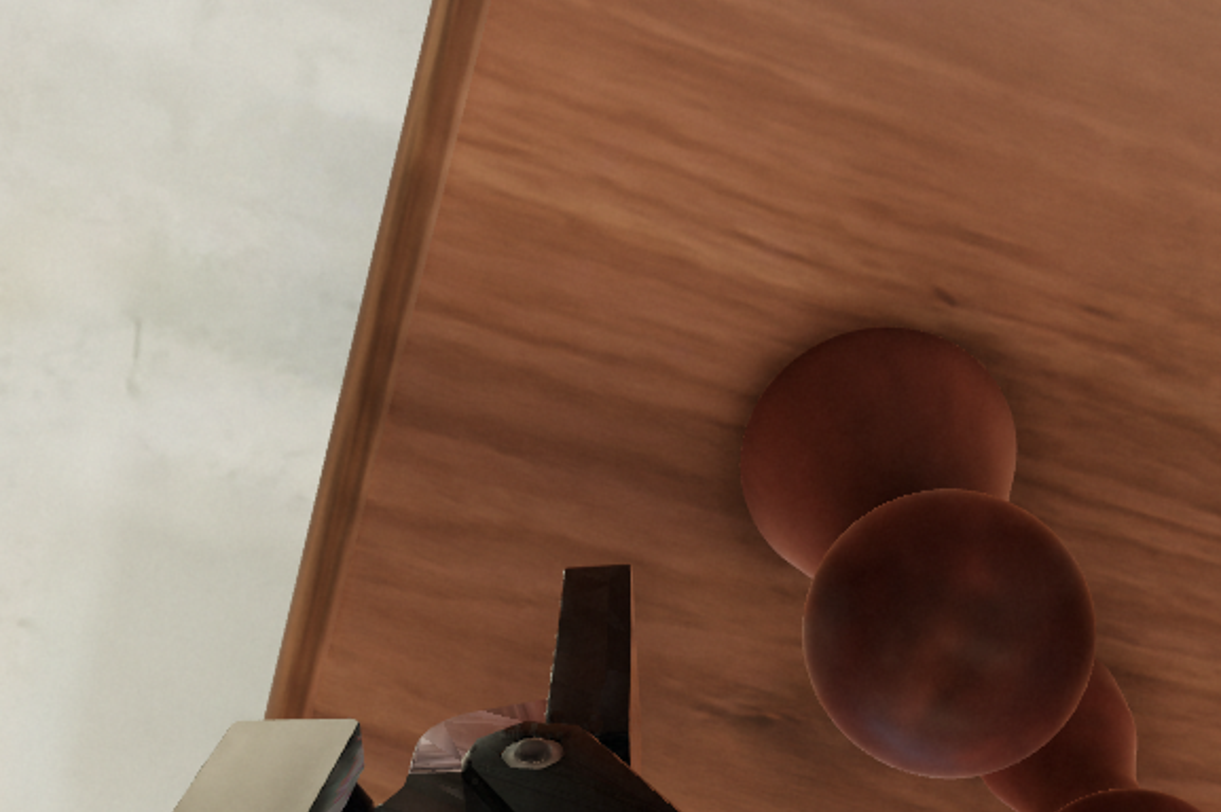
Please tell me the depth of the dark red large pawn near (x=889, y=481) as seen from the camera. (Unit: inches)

About 7.2 in.

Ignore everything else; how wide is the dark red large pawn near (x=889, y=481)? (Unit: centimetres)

About 2.5 cm.

